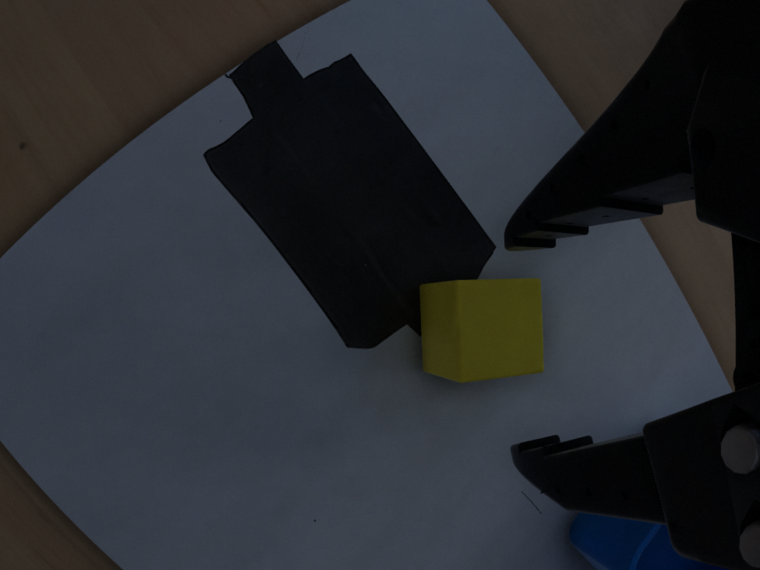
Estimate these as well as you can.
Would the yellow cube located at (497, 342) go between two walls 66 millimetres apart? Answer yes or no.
Yes.
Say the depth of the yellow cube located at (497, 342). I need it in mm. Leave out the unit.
127
